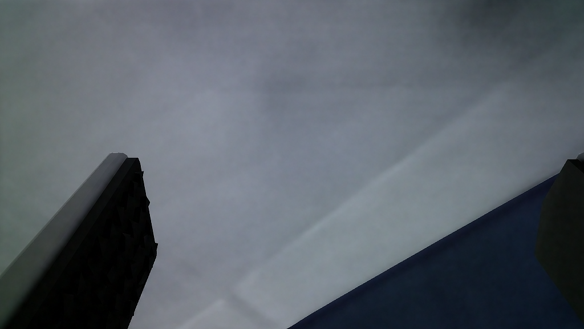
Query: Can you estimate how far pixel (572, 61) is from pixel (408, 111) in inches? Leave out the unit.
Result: 2.5
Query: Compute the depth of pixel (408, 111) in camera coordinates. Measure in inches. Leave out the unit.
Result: 7.0
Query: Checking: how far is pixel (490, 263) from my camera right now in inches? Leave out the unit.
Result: 8.2
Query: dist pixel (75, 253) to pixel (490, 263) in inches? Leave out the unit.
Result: 7.7
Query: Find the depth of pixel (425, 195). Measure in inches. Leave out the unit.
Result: 8.2
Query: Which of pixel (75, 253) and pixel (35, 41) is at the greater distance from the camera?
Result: pixel (35, 41)
